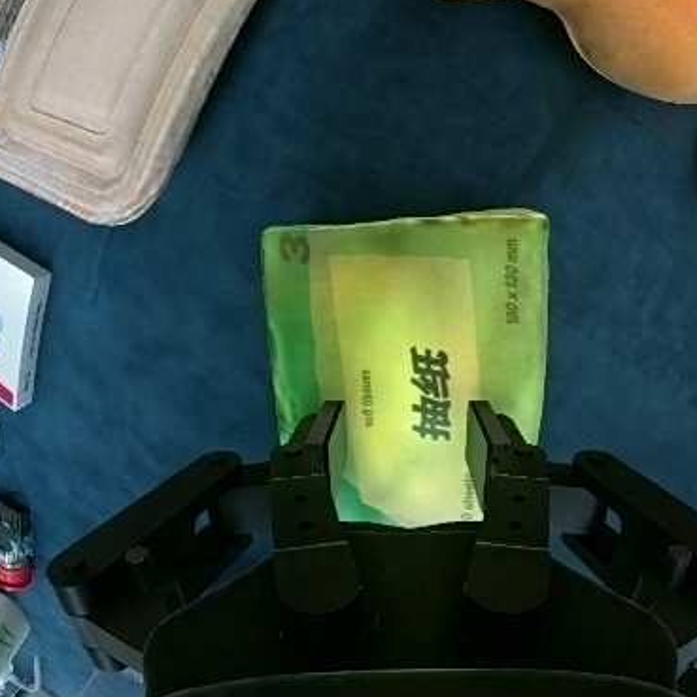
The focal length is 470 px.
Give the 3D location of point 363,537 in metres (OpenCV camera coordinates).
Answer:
(0.002, 0.035, 0.083)

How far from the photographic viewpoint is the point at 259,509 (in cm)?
11.1

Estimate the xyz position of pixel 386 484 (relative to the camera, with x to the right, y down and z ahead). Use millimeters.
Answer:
(13, 49, 163)

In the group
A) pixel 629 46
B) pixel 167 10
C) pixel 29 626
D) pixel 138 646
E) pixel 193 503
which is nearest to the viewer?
pixel 138 646

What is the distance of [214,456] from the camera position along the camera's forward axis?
0.366ft

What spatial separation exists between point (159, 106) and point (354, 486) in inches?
6.36

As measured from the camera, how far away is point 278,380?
15.9cm

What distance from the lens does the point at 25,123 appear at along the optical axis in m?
0.166

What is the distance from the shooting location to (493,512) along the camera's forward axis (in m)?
0.078

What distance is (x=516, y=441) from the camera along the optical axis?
12.7 centimetres

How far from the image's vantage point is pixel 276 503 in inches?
3.33

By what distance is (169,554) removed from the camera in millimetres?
86

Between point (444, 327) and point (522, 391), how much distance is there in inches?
1.35

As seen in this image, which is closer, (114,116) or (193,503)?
(193,503)

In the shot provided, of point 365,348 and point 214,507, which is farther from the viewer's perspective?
point 365,348

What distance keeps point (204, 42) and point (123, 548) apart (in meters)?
0.168

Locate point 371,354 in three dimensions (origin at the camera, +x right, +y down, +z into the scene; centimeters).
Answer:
(0.7, 0.2, 15.2)

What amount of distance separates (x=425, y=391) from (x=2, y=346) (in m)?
0.250

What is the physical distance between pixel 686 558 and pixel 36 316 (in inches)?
11.99

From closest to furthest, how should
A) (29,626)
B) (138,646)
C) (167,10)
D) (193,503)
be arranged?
(138,646), (193,503), (167,10), (29,626)

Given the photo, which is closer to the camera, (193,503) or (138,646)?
(138,646)

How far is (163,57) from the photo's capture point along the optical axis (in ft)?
0.503

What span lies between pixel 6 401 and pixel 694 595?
33.4 cm
